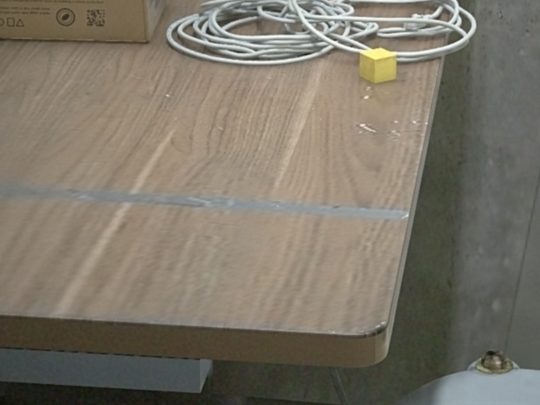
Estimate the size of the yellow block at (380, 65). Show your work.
True size ~ 3.4 cm
Edges: (360, 65), (396, 65)
Size in pixels = 396 - 360 = 36 px
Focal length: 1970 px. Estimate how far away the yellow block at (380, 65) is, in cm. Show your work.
Depth = focal length * true size / size in pixels = 1970 * 3.4 / 36 = 186.1 cm
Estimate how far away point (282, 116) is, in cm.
172.1
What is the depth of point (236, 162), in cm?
161.2
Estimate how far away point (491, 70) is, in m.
2.801
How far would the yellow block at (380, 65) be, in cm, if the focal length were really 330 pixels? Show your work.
Depth = focal length * true size / size in pixels = 330 * 3.4 / 36 = 31.2 cm
